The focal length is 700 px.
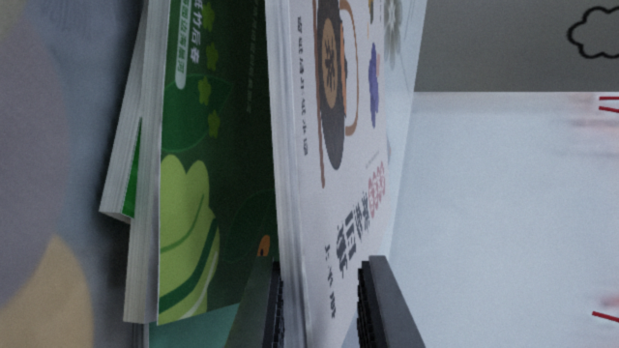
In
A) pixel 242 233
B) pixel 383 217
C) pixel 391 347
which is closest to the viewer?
pixel 391 347

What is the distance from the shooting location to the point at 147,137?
0.168 meters

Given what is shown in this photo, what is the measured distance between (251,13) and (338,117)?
0.045m

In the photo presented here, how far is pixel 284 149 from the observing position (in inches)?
6.75

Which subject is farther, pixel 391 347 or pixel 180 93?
pixel 180 93

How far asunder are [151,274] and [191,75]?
51 millimetres

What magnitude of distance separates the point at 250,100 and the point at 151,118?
55 mm

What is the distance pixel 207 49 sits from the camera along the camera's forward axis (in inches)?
7.44

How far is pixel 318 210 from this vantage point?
19.7 cm

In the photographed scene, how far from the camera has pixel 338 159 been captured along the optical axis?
23.2cm

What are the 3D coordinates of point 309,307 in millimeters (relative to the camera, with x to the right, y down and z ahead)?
(0, 34, 178)

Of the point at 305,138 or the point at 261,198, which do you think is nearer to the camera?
the point at 305,138

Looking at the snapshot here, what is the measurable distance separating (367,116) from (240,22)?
0.371 feet

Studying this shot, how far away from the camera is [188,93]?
18.0 centimetres

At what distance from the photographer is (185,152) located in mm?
179

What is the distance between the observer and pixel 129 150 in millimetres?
167

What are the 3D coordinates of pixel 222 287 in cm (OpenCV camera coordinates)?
(-2.5, 3.3, 20.2)

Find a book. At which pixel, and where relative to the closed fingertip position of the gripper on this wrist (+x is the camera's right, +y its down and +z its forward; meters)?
(111, 199), offset (-0.049, -0.027, -0.022)
